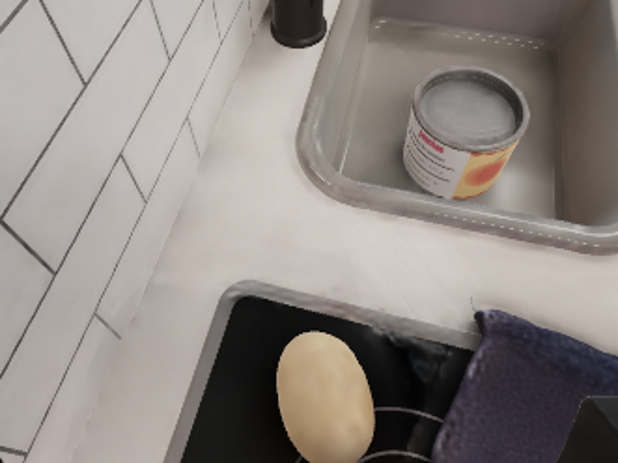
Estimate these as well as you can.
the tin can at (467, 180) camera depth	31cm.
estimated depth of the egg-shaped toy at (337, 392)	19cm.
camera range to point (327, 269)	25cm.
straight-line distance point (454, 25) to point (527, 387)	29cm.
